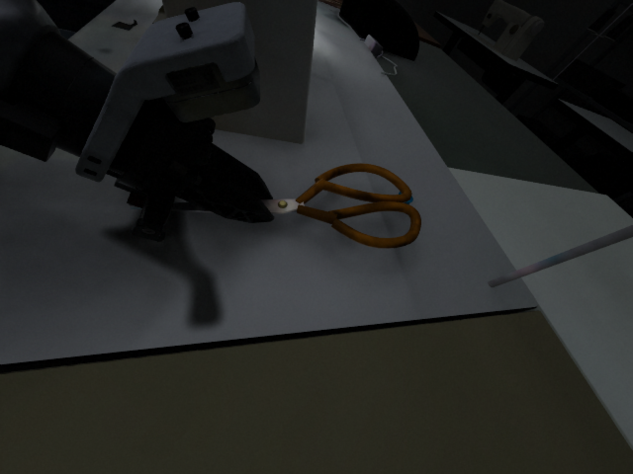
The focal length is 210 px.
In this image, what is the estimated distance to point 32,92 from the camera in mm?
85

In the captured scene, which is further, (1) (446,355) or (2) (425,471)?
(1) (446,355)

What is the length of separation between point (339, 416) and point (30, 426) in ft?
0.550

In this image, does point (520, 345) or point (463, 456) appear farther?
point (520, 345)

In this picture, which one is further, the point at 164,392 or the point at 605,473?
the point at 605,473

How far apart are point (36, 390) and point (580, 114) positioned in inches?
79.78

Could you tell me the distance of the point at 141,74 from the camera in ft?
0.271

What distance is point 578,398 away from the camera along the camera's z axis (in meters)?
0.207

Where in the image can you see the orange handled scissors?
[382,203]

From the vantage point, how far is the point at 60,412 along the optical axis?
0.114 meters

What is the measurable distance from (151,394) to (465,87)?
1.120 m

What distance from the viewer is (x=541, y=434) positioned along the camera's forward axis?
0.178 m

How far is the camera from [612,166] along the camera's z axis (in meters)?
1.105

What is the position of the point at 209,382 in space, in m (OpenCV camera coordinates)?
(-0.069, 0.093, 0.137)

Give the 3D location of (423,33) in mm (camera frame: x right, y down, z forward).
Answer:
(559, -1064, 1115)

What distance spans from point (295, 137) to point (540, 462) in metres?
0.392

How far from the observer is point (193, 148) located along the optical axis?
0.118m

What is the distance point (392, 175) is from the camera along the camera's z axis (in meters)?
0.245
